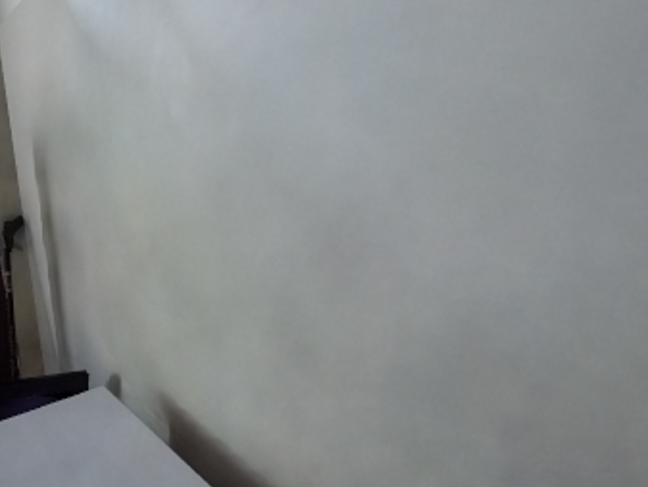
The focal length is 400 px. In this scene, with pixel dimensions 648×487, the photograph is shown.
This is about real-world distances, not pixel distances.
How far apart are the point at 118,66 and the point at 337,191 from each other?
514 millimetres

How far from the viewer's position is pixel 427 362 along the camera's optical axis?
0.38 meters

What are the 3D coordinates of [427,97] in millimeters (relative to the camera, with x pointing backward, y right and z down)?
(-370, 67, -108)

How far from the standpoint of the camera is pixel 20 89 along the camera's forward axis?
41.36 inches

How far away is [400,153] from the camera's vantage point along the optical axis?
0.39 metres

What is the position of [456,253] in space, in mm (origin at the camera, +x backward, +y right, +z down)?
(-362, 93, 14)

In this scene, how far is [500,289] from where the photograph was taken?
34.5 centimetres

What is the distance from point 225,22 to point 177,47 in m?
0.11

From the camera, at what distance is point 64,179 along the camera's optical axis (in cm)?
90.6

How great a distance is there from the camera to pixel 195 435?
0.64 metres

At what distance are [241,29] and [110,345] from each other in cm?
73.3

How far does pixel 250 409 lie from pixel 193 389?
153 millimetres

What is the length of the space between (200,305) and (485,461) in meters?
0.41

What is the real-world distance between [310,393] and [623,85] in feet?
1.18

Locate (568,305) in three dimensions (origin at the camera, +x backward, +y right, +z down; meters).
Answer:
(-0.322, 0.152, 0.049)

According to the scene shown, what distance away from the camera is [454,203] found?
1.187ft

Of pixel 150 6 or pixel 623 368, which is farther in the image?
pixel 150 6

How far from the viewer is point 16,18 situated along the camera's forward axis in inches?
39.04

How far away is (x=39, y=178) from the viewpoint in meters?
1.04
